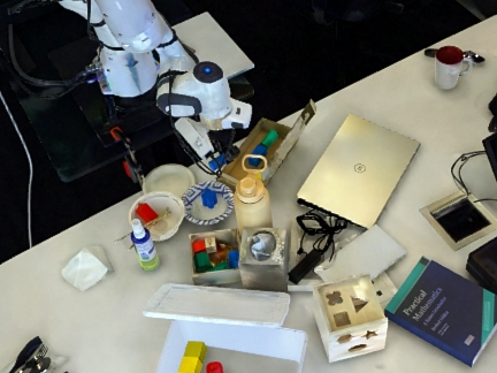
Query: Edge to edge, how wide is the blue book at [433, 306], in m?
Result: 0.24
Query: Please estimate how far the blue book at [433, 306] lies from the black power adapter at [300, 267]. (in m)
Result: 0.34
